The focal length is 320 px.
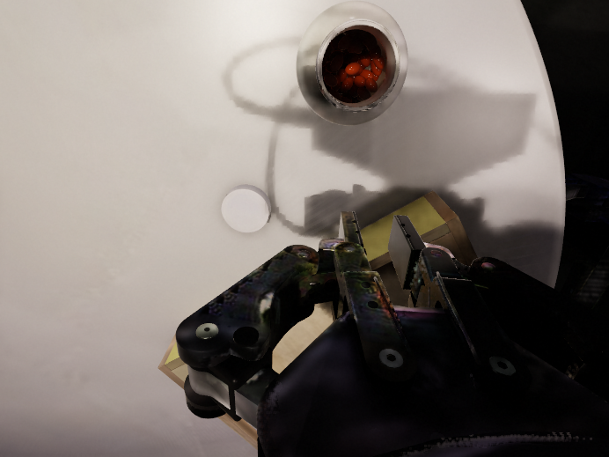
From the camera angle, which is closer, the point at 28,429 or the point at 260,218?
the point at 260,218

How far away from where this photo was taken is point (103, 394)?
0.39 meters

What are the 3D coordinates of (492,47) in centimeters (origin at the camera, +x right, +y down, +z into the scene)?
(12.8, -12.3, 21.3)

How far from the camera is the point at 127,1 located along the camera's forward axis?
0.21 metres

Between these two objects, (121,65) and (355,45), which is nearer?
(355,45)

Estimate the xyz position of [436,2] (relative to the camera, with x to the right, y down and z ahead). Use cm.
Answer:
(8.6, -14.6, 20.2)

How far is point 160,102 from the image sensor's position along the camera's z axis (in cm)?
23.4

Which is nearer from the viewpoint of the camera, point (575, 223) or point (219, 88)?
point (219, 88)

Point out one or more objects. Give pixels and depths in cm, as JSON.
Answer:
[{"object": "white container", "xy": [319, 61], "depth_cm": 13.4}, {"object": "white lid", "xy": [242, 208], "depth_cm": 26.0}]

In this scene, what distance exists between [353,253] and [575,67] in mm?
1577

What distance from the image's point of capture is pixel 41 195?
0.27 meters

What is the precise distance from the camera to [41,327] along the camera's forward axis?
13.33 inches

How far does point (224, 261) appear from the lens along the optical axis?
296mm

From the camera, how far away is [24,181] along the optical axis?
265mm

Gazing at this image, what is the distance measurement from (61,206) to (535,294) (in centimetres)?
33.4

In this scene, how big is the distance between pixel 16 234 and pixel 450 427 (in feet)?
1.20

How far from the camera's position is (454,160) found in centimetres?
24.9

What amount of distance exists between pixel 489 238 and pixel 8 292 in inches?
18.15
